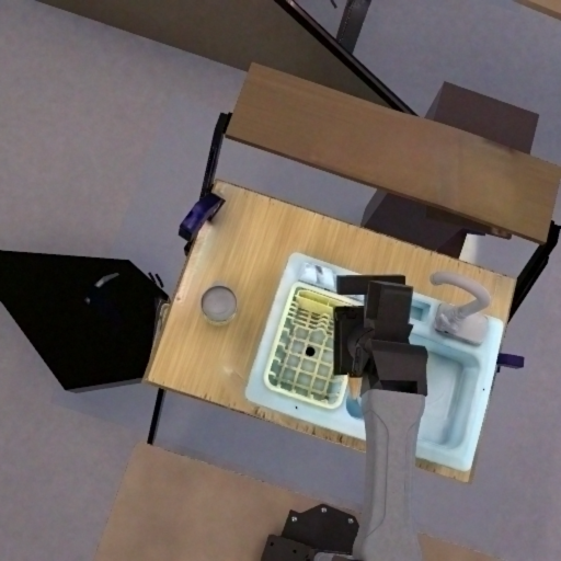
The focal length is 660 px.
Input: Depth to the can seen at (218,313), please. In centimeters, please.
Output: 112.3cm.
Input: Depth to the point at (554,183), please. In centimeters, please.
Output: 120.3cm.
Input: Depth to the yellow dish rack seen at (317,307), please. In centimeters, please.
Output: 111.3cm.
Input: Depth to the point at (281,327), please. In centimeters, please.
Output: 108.6cm.
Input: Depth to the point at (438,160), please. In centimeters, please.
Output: 119.2cm.
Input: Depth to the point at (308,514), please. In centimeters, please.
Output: 113.4cm.
